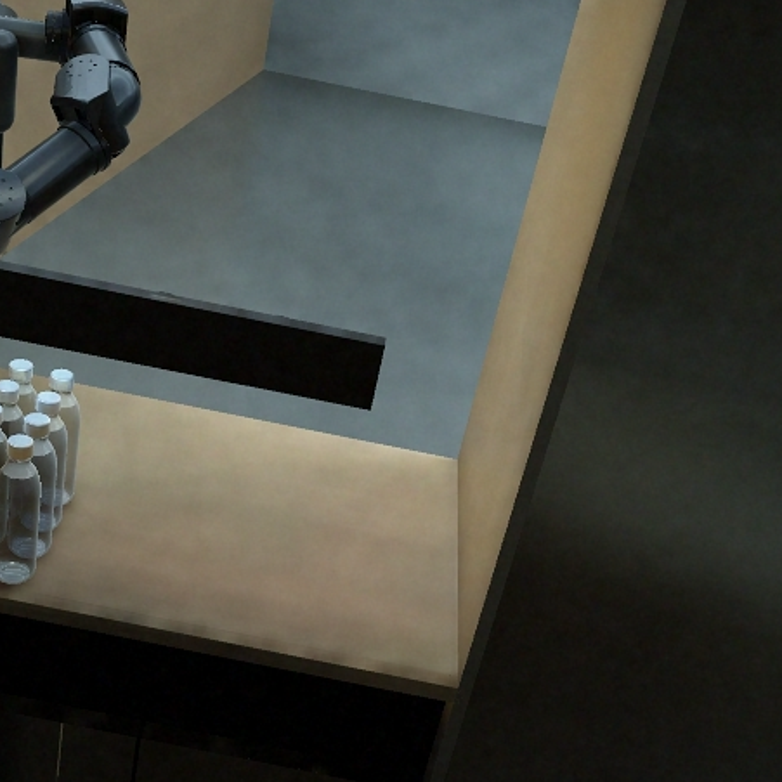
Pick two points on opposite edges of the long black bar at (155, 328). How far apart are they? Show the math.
Actual size ≈ 8.7 cm
Edges: (148, 365), (163, 291)
Size in pixels = √((163 − 148)² + (365 − 291)²) = 76 px
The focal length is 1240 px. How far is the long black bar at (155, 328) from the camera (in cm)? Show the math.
Depth = focal length × actual size ÷ size in pixels = 1240 × 8.7 ÷ 76 = 141.9 cm
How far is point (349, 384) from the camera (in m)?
1.401
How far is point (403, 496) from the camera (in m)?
1.960
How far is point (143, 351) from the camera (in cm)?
140.4
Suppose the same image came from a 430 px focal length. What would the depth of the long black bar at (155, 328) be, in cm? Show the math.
Depth = focal length × actual size ÷ size in pixels = 430 × 8.7 ÷ 76 = 49.2 cm
